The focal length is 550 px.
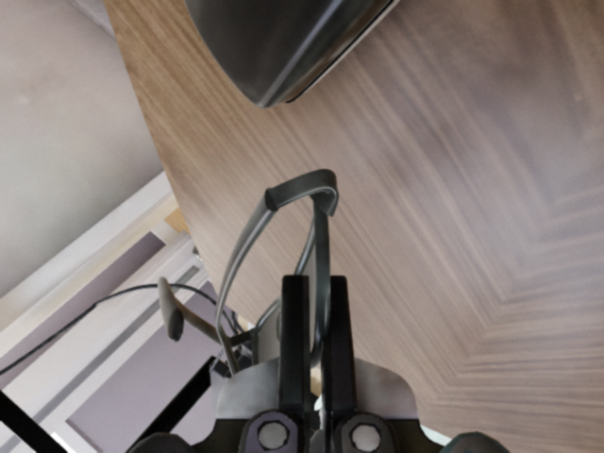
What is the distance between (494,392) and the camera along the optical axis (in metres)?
0.279

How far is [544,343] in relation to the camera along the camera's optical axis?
0.230 meters

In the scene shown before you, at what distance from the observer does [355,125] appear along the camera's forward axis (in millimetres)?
213

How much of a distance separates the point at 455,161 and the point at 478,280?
61 millimetres

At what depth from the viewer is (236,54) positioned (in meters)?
0.181

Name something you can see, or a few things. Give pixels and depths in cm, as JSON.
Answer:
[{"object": "sunglasses", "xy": [267, 339], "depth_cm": 22.8}]

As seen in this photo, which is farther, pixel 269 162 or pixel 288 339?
pixel 269 162

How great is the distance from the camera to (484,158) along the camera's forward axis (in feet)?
0.608

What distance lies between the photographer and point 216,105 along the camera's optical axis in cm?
26.2

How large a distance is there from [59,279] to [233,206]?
4.302 feet

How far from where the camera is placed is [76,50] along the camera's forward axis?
1.863m

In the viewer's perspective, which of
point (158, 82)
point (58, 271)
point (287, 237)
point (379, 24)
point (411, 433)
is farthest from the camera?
point (58, 271)

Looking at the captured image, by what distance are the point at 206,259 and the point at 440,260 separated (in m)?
0.208

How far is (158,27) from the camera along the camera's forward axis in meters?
0.249

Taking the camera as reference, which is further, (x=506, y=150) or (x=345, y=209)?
(x=345, y=209)

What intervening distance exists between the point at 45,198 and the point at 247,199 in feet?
4.805

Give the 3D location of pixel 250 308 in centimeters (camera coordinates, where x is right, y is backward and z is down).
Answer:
(-3.8, -40.9, 6.1)

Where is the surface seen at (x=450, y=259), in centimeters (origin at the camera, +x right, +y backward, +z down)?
(6.2, -23.1, 1.4)
